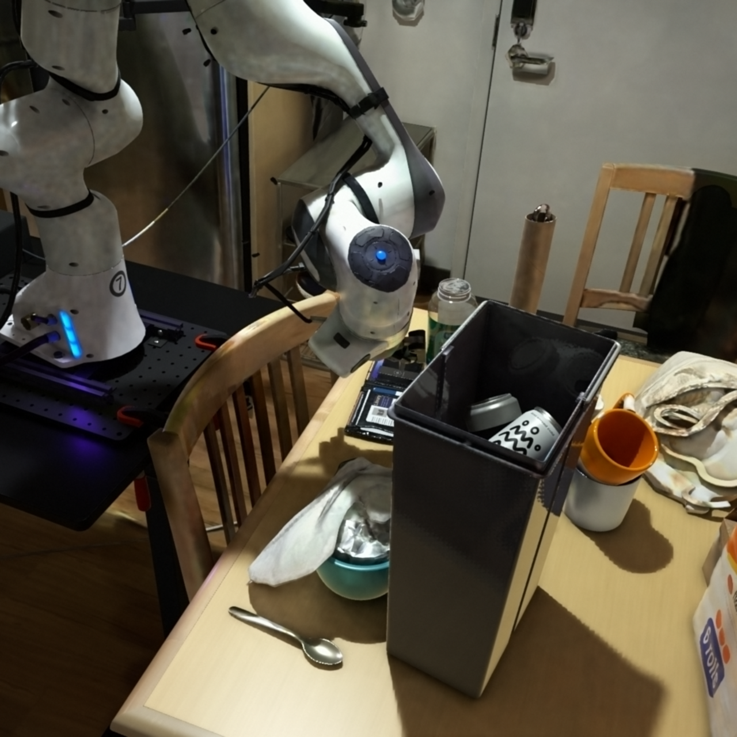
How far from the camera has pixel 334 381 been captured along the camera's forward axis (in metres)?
1.439

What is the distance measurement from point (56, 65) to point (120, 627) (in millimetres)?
1279

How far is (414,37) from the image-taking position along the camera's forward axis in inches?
102.55

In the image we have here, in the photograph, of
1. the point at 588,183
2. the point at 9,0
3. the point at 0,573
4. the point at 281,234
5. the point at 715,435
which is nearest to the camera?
the point at 715,435

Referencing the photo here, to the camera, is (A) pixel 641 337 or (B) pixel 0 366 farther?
(A) pixel 641 337

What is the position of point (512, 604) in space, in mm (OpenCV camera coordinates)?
(147, 240, 829)

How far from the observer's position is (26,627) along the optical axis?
5.939 ft

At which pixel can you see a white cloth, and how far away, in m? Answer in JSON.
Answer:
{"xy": [291, 552], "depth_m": 0.916}

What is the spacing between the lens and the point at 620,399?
106.5 centimetres

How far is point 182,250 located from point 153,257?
108 mm

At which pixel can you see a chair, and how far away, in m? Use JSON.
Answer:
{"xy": [256, 344], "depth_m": 1.241}

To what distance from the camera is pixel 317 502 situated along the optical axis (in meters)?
0.967

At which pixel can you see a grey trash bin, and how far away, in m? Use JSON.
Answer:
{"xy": [444, 475], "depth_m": 0.716}

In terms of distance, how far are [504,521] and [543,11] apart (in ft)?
6.979

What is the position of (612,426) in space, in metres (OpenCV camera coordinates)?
(0.315, 0.076, 1.053)

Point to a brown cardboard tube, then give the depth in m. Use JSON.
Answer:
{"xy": [532, 282], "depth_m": 1.223}

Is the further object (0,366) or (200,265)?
(200,265)

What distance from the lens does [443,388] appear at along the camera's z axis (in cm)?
79.5

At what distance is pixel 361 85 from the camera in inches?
34.87

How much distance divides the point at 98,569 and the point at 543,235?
1.365m

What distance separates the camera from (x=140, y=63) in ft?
6.646
